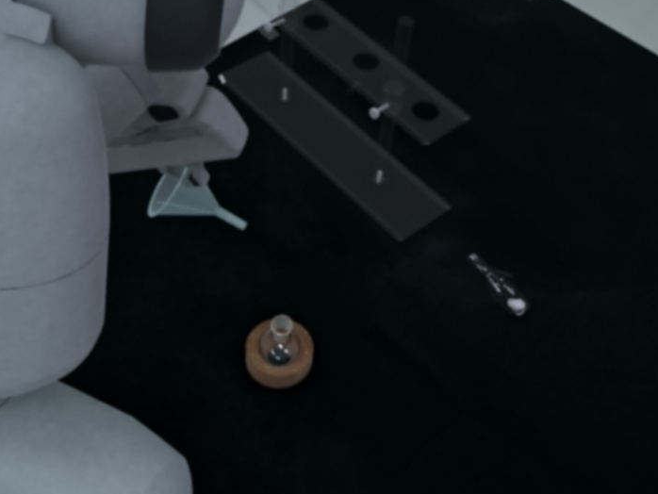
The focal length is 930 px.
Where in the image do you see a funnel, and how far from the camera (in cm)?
(175,201), 108.8 cm

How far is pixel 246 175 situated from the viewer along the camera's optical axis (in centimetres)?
130.0

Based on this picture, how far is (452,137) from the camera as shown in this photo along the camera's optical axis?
1377 millimetres

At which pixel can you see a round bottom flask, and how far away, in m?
(275, 351), 1.070 m

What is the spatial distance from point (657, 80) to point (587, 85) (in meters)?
0.12

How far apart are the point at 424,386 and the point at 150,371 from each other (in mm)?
326

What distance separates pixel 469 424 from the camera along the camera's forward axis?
3.551ft

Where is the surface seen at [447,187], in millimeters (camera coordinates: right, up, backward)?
(168, 85, -1314)

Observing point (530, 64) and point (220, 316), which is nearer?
point (220, 316)

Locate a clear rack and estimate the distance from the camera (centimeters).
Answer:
[387,194], 128.3 centimeters

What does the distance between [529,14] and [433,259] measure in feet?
1.89

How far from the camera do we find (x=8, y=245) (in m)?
0.46

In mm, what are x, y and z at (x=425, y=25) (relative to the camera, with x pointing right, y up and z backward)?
(161, 368, -1536)

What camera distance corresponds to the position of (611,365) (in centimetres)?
114.7

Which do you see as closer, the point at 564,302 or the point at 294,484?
the point at 294,484

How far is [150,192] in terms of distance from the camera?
4.163ft

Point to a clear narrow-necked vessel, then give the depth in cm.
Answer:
(515,301), 118.1 cm

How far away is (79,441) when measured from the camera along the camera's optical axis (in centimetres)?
58.1

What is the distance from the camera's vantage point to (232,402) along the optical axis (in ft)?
3.54

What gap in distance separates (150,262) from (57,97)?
30.06 inches

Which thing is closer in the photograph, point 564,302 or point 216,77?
point 564,302
